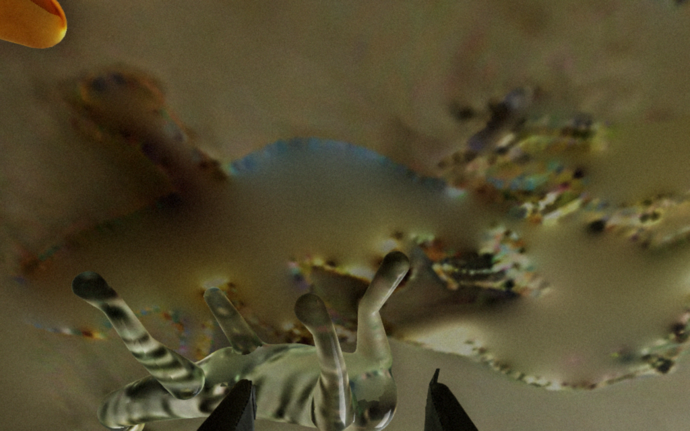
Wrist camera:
In this image, which is closer: the point at [91, 283] or the point at [209, 370]?
(A) the point at [209, 370]
(B) the point at [91, 283]

B

In this image, which is closer: the point at [15, 29] or the point at [317, 417]?
(A) the point at [317, 417]
(B) the point at [15, 29]

B

Say the depth of the point at [381, 352].
(A) 0.123 meters
(B) 0.031 meters
(C) 0.062 meters

A

